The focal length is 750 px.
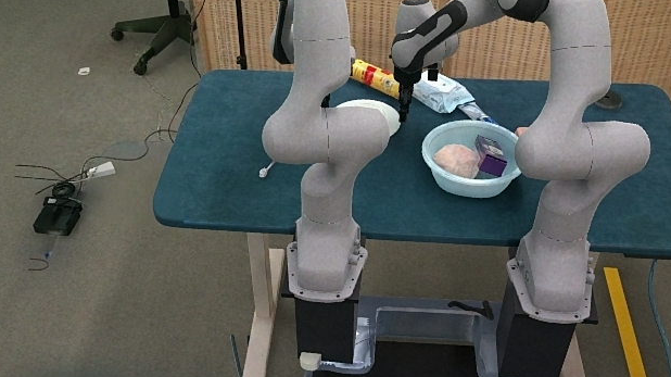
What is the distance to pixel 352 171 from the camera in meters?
1.52

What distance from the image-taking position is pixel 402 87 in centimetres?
200.5

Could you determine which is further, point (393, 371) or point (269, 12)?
point (269, 12)

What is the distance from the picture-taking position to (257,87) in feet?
7.48

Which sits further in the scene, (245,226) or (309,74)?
(245,226)

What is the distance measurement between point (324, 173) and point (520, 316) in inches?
20.25

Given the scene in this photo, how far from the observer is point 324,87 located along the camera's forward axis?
143.4cm

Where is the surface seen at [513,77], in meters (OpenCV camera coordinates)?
(0.644, -0.402, 2.750)

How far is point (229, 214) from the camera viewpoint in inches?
72.35

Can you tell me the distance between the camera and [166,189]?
1.91 metres

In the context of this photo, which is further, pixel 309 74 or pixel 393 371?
pixel 393 371

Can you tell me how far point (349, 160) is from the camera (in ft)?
4.91

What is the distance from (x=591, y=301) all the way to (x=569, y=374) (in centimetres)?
82.9

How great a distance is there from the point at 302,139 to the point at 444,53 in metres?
0.56

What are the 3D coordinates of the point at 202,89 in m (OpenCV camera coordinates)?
(-0.405, -0.301, 2.272)

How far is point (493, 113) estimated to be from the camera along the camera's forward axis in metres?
2.17

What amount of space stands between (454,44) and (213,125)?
2.356 feet
